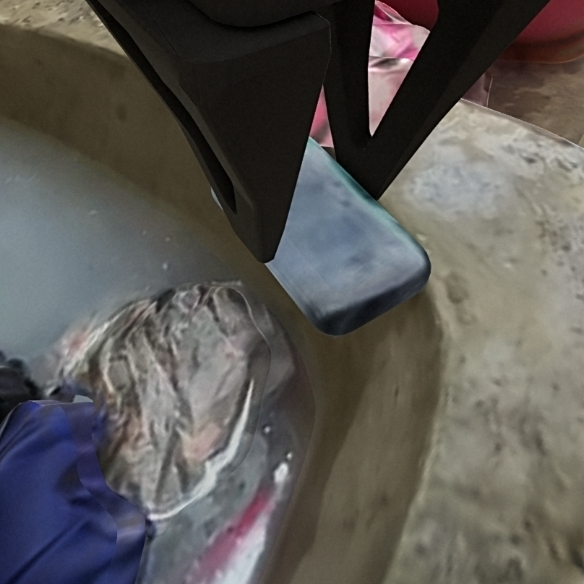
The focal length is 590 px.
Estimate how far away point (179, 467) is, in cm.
24.1
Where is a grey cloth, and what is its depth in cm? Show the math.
Location: (191, 384)
Endpoints: (96, 454), (260, 330)
Size in the image = sqrt((260 - 96)^2 + (454 - 330)^2) = 206 px
Real size: about 8.7 cm
Distance from the camera = focal length * real size / size in the image = 590 * 8.7 / 206 = 24.9 cm
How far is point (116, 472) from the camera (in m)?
0.239
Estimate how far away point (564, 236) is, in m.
0.242
